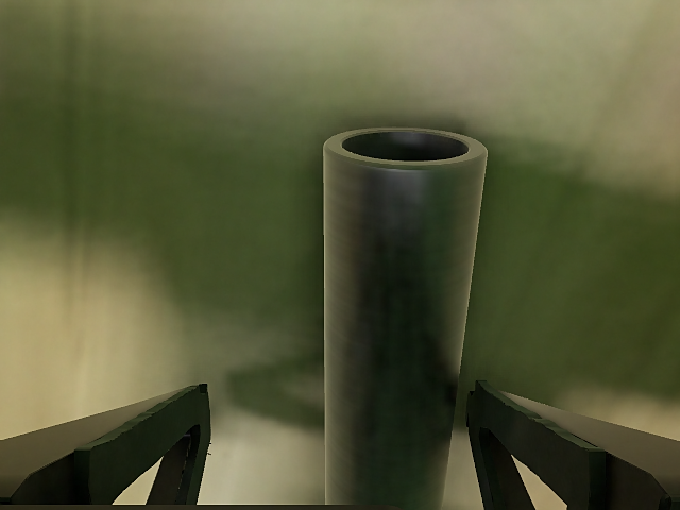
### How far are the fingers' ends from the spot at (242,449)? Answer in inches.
1.6in

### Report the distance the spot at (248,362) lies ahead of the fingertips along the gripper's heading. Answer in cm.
0.7cm

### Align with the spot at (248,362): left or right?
left

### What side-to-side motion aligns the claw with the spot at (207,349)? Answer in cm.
left 3.6cm

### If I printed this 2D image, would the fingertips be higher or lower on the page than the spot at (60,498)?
higher

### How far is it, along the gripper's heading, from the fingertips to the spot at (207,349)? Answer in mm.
7mm

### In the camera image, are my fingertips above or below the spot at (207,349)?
below

